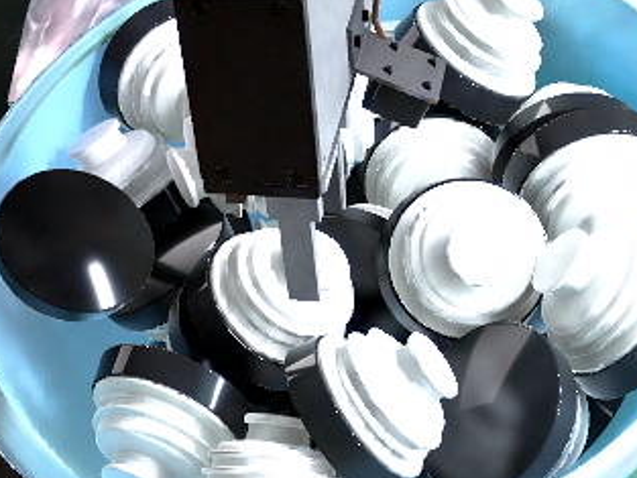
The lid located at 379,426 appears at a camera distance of 0.612 m.
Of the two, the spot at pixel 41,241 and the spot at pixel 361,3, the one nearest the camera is the spot at pixel 361,3.
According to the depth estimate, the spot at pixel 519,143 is 0.713 m from the camera.
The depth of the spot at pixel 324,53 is 0.524 m.
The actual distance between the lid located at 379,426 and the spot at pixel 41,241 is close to 0.189 m.
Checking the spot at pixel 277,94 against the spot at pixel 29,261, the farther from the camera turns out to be the spot at pixel 29,261.
